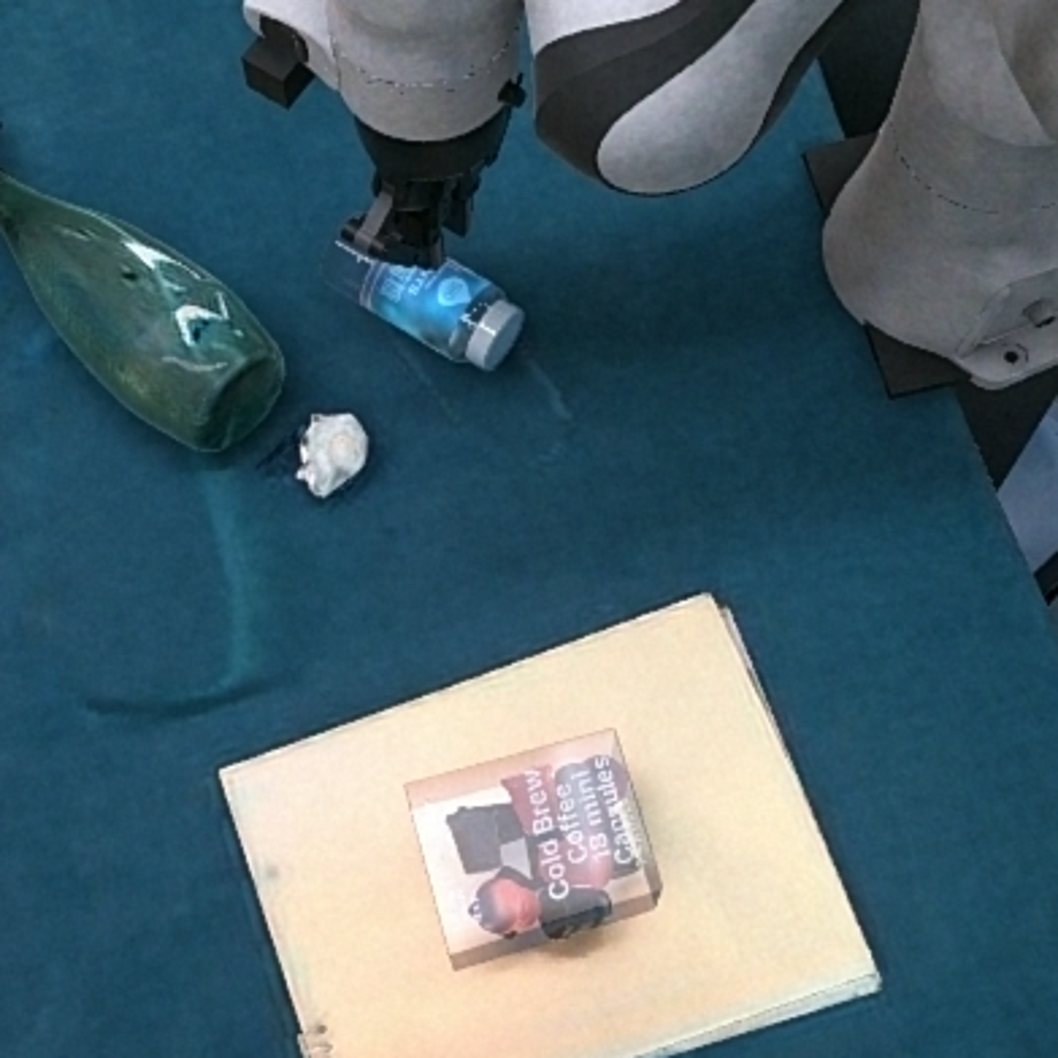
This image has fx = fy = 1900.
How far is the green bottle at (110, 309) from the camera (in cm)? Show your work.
Actual size ≈ 8.4 cm
Endpoints: (72, 348), (171, 249)
Size in the image = √((171 − 72)² + (348 − 249)²) = 140 px
Distance = focal length × actual size ÷ size in the image = 1900 × 8.4 ÷ 140 = 114.0 cm
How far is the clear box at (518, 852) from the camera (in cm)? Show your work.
Actual size ≈ 11.2 cm
Endpoints: (427, 877), (641, 819)
Size in the image = √((641 − 427)² + (877 − 819)²) = 222 px
Distance = focal length × actual size ÷ size in the image = 1900 × 11.2 ÷ 222 = 95.9 cm
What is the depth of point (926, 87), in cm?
94.1
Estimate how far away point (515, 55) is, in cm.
86.3
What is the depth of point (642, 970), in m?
0.997
